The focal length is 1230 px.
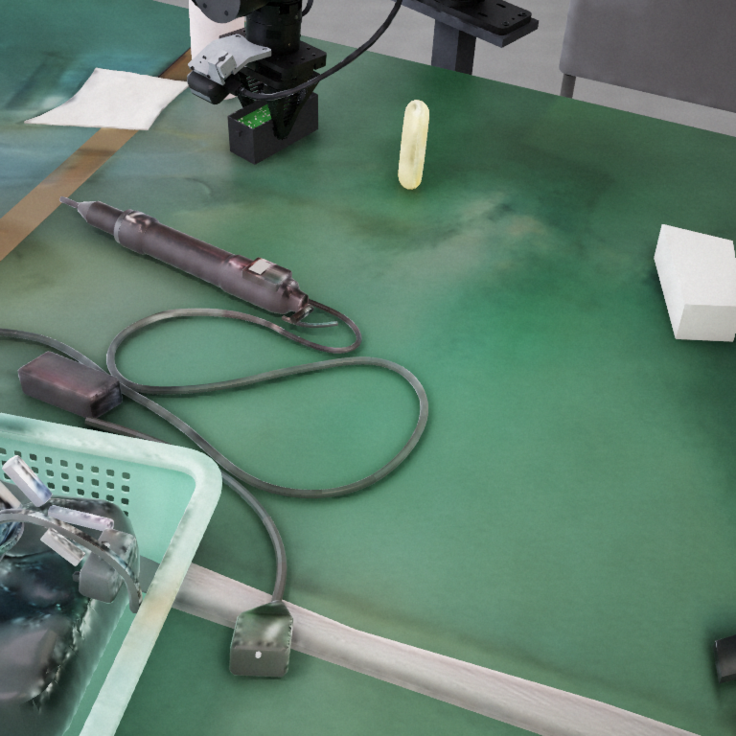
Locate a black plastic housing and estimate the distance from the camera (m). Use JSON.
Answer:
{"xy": [245, 147], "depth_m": 1.325}

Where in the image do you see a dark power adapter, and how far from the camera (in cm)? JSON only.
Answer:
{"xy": [268, 643], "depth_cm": 82.6}

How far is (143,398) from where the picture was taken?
1035 mm

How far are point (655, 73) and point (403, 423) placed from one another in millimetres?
1142

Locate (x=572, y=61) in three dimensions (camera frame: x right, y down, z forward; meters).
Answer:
(0.334, -0.500, 2.006)

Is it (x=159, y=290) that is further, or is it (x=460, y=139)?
(x=460, y=139)

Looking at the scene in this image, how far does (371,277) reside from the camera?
1.193 metres

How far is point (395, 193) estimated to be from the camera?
1.306 m

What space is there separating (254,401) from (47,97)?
0.568 m

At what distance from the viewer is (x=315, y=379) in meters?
1.079

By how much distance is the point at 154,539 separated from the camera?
906mm

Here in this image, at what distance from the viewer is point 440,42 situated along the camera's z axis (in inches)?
66.23

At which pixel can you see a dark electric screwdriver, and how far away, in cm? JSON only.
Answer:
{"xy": [175, 247], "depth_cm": 116.1}

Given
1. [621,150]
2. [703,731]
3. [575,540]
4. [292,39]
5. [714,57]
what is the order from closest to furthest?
[703,731], [575,540], [292,39], [621,150], [714,57]

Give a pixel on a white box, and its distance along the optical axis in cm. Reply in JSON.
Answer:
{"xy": [689, 287], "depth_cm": 113.7}

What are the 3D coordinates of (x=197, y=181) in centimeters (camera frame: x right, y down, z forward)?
(-18.0, -19.8, 130.3)

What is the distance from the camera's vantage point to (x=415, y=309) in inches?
45.66

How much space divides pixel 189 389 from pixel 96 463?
0.179 m

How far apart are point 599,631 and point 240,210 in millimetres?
597

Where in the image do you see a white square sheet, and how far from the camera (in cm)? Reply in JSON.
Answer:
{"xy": [117, 94], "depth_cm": 142.4}

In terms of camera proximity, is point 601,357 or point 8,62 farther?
point 8,62

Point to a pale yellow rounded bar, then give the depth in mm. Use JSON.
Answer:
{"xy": [414, 145], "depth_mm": 1263}

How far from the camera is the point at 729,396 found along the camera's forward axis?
1090 mm
